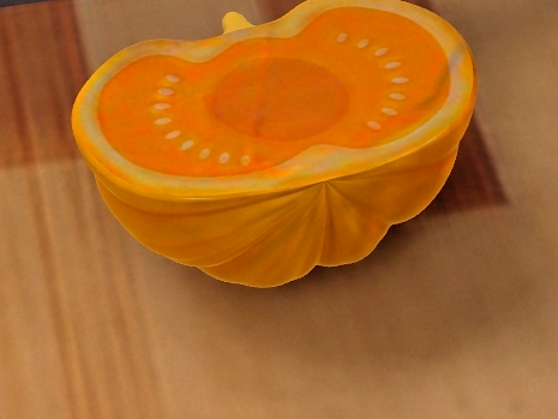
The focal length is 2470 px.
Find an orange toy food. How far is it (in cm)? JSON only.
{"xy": [324, 149], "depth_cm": 35.8}
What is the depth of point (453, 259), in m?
0.388
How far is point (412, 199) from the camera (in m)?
0.363
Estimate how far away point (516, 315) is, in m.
0.379
